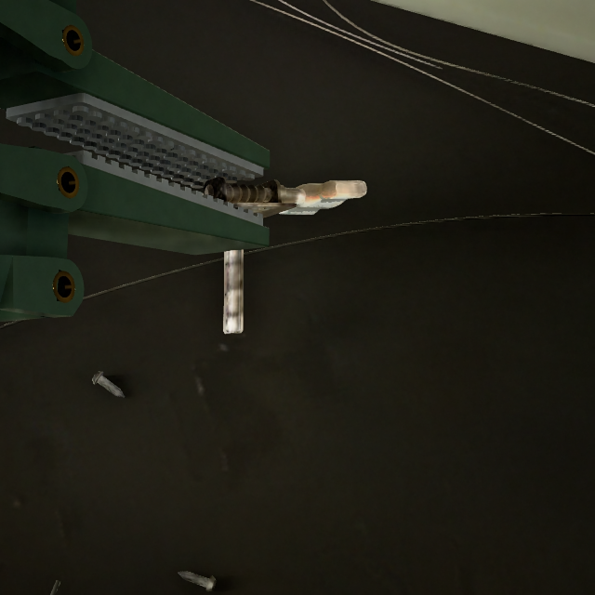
Prompt: what depth is the spot at pixel column 486, row 380 at
Report lengths in centimeters. Number only.
Response: 31.5

Prompt: Give the depth of the small screw at pixel column 193, row 576 relative to the camera. Report lengths in centimeters. Number only.
Response: 28.4

Prompt: Depth check: which is nearer the camera, the spot at pixel column 546, row 12 or the tuning peg at pixel column 291, row 199?
Response: tuning peg at pixel column 291, row 199

Prompt: Quick one: depth of the spot at pixel column 509, row 191, in centimeters? Number only.
Response: 34.3

Prompt: What's the camera's distance to the spot at pixel column 248, row 193, in centimeters? Number only.
Response: 29.4

Prompt: Is it more than 10 cm from the camera to the spot at pixel column 273, row 347? (yes/no)
Response: Yes.

Prompt: Find the depth of the spot at pixel column 573, row 565. Report lengths in centimeters. Number only.
Response: 29.4

Prompt: Give me the depth of the spot at pixel column 473, row 362. Report lengths in centimeters. Number only.
Response: 31.8

